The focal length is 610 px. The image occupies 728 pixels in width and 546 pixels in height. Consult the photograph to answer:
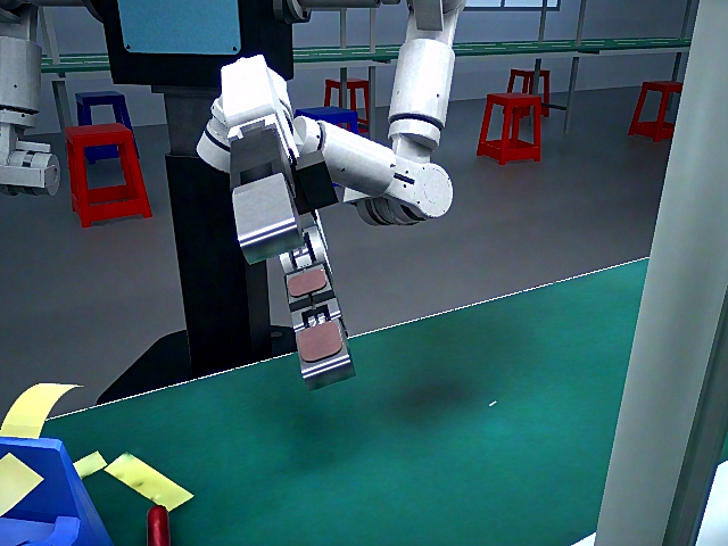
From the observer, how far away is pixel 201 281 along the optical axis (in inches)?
47.93

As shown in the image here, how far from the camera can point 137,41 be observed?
103.7 centimetres

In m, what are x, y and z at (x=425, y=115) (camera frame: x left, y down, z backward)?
(-0.098, -0.249, -0.965)

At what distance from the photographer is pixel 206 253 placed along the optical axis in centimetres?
118.9

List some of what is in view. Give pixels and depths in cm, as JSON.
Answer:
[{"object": "red screwdriver", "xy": [156, 516], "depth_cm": 36.8}]

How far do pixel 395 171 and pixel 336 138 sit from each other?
4.90 inches

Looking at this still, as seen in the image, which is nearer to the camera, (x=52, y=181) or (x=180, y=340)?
(x=52, y=181)

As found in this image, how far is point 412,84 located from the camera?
0.972 meters

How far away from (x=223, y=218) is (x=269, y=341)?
1.134 ft

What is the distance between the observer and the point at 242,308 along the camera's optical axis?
122.7 cm

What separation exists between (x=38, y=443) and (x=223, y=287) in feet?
2.963

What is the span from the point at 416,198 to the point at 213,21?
0.451 metres

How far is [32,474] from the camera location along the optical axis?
29.1cm

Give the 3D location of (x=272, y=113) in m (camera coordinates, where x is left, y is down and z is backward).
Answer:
(0.070, -0.122, -0.465)

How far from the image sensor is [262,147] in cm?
40.9

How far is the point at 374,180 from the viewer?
0.847m

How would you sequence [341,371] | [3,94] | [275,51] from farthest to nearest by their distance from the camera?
[3,94]
[275,51]
[341,371]

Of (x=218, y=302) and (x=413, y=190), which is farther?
(x=218, y=302)
